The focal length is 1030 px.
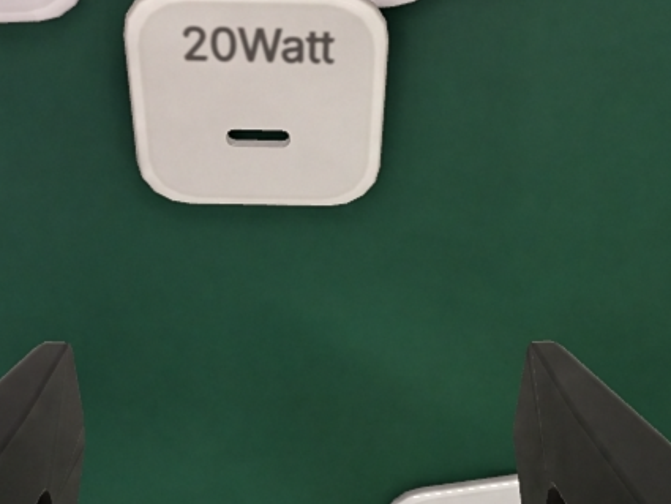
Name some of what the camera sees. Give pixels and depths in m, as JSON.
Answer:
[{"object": "white face plate", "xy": [236, 75], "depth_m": 0.125}]

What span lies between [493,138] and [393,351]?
3.8 centimetres

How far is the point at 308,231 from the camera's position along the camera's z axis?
14.4 cm

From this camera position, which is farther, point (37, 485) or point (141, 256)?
point (141, 256)

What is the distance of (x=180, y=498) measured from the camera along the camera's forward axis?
17.3cm

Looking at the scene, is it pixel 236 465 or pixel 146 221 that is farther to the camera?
pixel 236 465

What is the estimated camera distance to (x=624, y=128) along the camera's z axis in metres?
0.136

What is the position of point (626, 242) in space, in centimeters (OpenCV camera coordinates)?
(4.2, -0.1, 14.7)

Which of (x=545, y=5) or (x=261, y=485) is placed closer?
(x=545, y=5)

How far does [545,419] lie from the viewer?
0.327ft

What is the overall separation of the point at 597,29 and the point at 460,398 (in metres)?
0.063

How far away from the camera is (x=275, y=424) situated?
164 mm

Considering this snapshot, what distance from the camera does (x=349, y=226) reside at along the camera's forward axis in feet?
0.470

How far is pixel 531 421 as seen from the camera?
10.6cm

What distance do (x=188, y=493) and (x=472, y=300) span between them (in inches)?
2.32

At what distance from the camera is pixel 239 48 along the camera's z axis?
0.123m

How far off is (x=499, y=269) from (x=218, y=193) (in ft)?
0.139

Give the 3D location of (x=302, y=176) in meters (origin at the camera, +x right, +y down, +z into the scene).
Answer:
(-0.004, -0.010, 0.135)
